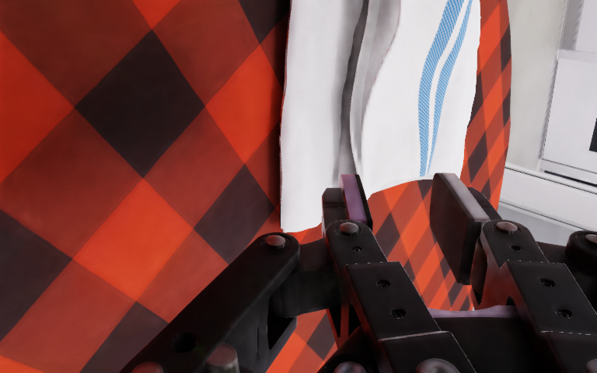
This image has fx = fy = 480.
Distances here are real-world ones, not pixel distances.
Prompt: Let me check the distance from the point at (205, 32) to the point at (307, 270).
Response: about 11.9 centimetres

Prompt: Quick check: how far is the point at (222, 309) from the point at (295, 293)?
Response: about 2.6 centimetres

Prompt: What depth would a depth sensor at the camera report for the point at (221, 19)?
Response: about 19.8 centimetres

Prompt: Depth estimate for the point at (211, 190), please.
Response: about 22.5 centimetres

